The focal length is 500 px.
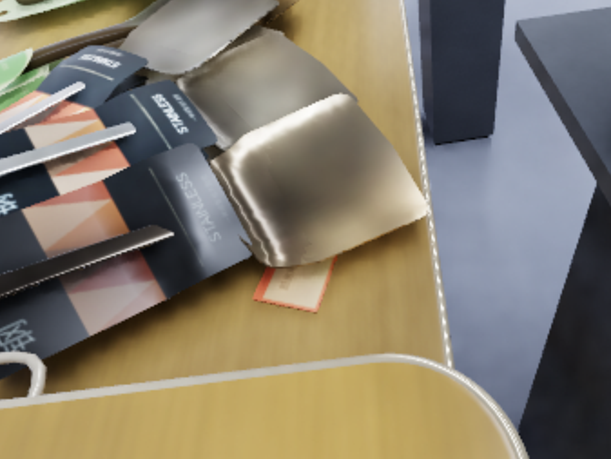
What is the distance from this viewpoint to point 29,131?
31.1 centimetres

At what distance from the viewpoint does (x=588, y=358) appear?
0.364 meters

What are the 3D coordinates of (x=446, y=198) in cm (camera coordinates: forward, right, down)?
(98.9, 30.2, -6.3)

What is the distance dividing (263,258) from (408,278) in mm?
74

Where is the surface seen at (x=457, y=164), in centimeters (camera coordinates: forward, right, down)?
(104.5, 34.3, -14.2)

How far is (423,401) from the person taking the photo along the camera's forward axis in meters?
0.154

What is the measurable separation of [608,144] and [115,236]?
229 mm

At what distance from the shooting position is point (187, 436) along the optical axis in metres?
0.169

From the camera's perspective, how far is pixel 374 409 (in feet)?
0.517

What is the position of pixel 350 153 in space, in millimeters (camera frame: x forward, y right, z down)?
(289, 31, -43)

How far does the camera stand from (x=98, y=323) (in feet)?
0.826

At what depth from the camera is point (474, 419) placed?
14.6 cm

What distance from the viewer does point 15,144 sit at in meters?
0.304

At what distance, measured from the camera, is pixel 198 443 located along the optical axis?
16.7cm

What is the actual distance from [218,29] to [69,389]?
0.241m
